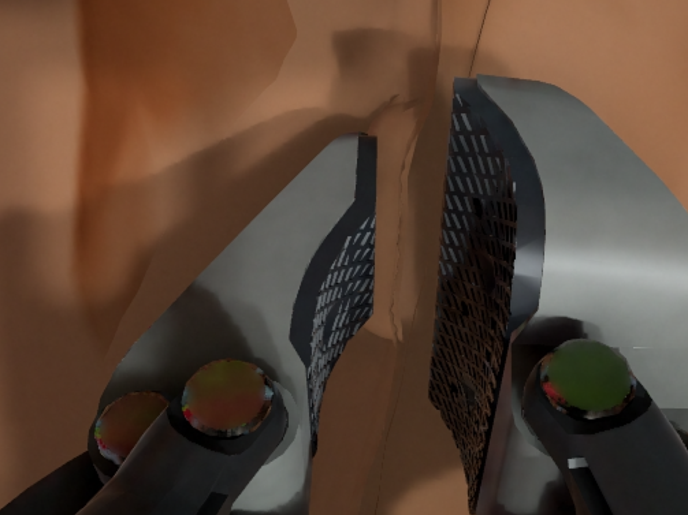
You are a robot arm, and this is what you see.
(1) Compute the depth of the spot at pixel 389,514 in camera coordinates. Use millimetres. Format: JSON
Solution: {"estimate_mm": 156}
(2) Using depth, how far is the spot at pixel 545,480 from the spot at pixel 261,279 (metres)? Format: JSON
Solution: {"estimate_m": 0.037}
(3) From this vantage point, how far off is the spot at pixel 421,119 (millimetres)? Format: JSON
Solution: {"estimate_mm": 122}
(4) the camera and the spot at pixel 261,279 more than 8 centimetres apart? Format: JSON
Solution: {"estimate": true}
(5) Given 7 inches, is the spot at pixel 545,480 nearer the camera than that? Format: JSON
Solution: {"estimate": true}
